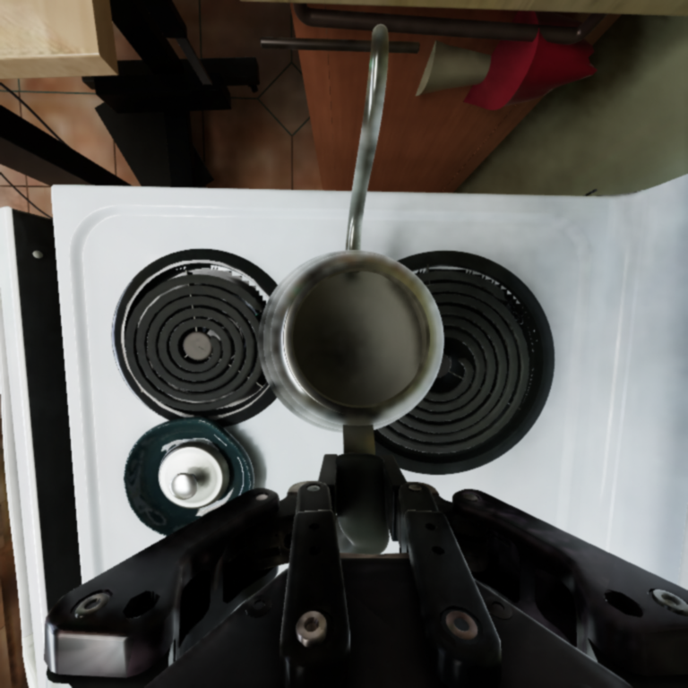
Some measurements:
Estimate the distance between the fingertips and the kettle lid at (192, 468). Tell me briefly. Close to 23.2 cm.
